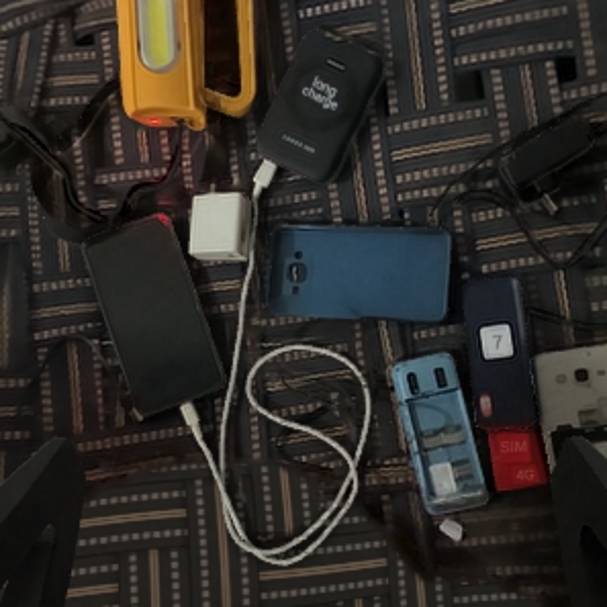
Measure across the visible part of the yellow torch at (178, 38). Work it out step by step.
Actual span: about 10.6 cm
Edges: (119, 42), (255, 33)
Span in the image = sqrt((255 - 119)^2 + (42 - 33)^2) = 136 px
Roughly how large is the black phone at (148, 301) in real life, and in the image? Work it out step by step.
Actual span: about 15.4 cm
Edges: (122, 227), (184, 402)
Span in the image = sqrt((184 - 122)^2 + (402 - 227)^2) = 186 px
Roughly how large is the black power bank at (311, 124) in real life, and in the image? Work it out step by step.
Actual span: about 11.3 cm
Edges: (290, 170), (350, 41)
Span in the image = sqrt((350 - 290)^2 + (170 - 41)^2) = 142 px
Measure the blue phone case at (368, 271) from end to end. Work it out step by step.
Actual span: about 14.4 cm
Edges: (269, 268), (449, 275)
Span in the image = sqrt((449 - 269)^2 + (275 - 268)^2) = 180 px
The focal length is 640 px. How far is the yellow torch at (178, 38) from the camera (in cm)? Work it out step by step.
Depth = focal length * actual span / span in the image = 640 * 10.6 / 136 = 49.9 cm
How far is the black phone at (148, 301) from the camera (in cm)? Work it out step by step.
Depth = focal length * actual span / span in the image = 640 * 15.4 / 186 = 53.0 cm
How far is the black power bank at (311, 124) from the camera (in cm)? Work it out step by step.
Depth = focal length * actual span / span in the image = 640 * 11.3 / 142 = 50.9 cm
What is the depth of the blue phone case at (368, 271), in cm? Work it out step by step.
Depth = focal length * actual span / span in the image = 640 * 14.4 / 180 = 51.2 cm
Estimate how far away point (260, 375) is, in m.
0.527
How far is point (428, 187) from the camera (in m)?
0.515
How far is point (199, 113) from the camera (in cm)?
51.9
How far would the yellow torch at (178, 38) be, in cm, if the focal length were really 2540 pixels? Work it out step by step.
Depth = focal length * actual span / span in the image = 2540 * 10.6 / 136 = 198.0 cm
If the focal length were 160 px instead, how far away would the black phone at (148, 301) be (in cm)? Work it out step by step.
Depth = focal length * actual span / span in the image = 160 * 15.4 / 186 = 13.2 cm
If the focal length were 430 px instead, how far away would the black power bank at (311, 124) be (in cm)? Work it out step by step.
Depth = focal length * actual span / span in the image = 430 * 11.3 / 142 = 34.2 cm
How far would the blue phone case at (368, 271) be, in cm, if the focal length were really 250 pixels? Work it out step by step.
Depth = focal length * actual span / span in the image = 250 * 14.4 / 180 = 20.0 cm
